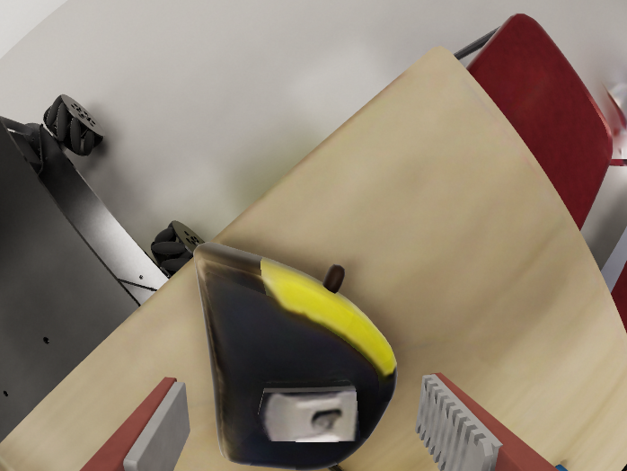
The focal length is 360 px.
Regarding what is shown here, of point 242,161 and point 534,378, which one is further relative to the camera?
point 242,161

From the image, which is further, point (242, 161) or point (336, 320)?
point (242, 161)

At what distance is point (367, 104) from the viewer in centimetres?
14.1

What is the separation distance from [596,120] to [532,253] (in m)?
0.55

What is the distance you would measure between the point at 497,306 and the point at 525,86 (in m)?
0.47

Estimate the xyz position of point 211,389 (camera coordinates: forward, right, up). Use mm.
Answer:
(141, -43, -67)

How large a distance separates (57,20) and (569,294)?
1199mm

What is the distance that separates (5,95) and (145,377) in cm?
107.9

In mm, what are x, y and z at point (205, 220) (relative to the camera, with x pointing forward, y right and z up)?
(773, -239, 32)

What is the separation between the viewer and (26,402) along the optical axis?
1.499 feet

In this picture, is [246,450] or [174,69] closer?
[246,450]

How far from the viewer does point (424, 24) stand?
79.2 centimetres

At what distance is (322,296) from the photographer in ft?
0.36

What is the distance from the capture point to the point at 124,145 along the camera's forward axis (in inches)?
29.42

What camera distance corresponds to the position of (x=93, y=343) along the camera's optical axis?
464mm

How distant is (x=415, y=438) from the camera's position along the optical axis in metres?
0.15

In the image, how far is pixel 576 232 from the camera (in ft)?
0.50

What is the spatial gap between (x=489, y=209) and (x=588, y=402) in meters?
0.15

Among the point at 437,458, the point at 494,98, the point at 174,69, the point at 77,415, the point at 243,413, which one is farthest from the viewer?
the point at 174,69

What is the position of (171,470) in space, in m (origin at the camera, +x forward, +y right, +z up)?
(0.073, -0.034, -0.061)

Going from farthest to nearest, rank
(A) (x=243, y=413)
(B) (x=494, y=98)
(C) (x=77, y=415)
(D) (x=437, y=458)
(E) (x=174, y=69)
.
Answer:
1. (E) (x=174, y=69)
2. (B) (x=494, y=98)
3. (C) (x=77, y=415)
4. (A) (x=243, y=413)
5. (D) (x=437, y=458)

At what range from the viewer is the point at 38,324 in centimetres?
45.4

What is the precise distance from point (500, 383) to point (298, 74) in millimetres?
773
